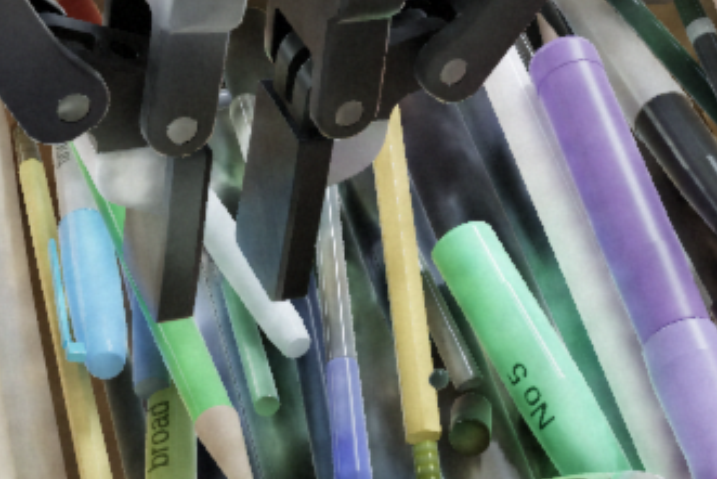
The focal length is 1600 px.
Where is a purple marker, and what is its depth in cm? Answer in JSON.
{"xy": [666, 272], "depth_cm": 34.7}
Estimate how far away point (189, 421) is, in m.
0.33
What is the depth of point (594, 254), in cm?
36.5
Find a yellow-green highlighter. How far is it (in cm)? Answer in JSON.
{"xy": [176, 471], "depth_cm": 31.7}
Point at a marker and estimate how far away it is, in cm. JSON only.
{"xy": [76, 198], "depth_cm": 37.0}
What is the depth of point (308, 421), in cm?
33.5
